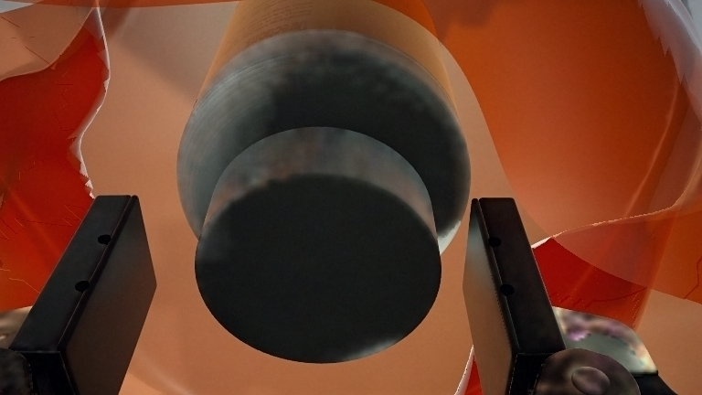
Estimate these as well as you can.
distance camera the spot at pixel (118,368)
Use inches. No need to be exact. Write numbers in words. Four inches
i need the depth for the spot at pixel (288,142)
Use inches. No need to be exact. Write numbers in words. Four inches
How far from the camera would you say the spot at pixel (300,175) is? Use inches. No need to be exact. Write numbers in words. Four inches
